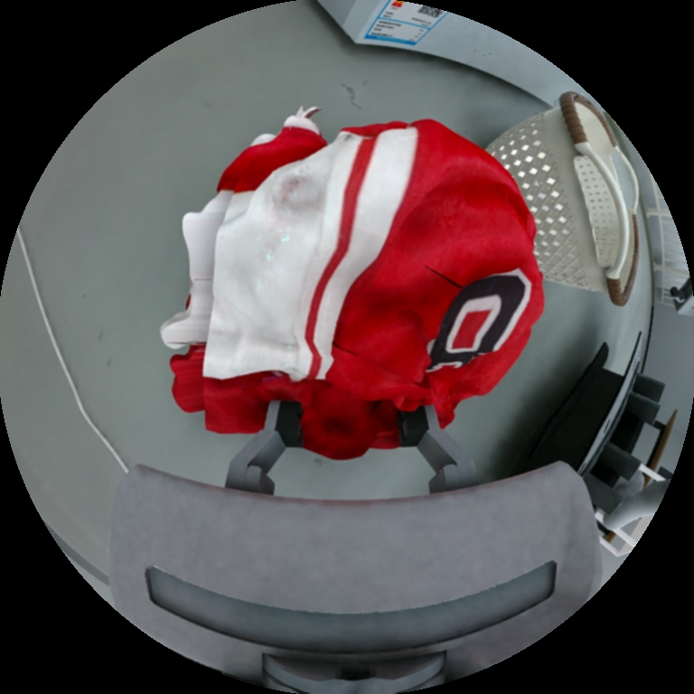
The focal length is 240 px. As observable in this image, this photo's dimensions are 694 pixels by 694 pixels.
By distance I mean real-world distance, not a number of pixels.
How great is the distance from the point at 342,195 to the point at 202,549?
10.9 cm

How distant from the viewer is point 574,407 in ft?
1.039

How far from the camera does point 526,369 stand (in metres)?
0.318

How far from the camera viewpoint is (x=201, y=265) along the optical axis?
0.088 m

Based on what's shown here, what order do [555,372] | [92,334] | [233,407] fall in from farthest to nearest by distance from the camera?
[555,372] > [92,334] > [233,407]

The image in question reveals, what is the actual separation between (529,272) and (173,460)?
1.048 ft

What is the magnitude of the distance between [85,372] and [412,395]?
303mm

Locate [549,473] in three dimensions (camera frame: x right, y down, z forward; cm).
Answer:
(8.2, 5.1, 6.3)

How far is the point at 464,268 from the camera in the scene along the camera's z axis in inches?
2.41

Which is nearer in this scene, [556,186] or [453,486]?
[453,486]

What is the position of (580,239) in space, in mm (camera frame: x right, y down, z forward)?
(212, -98, 129)

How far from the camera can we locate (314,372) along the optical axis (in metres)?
0.089

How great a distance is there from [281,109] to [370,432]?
0.274 metres

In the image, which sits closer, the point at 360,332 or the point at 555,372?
the point at 360,332

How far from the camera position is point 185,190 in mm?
141

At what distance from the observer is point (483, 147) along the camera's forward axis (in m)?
0.202

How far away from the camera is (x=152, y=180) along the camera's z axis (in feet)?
0.415
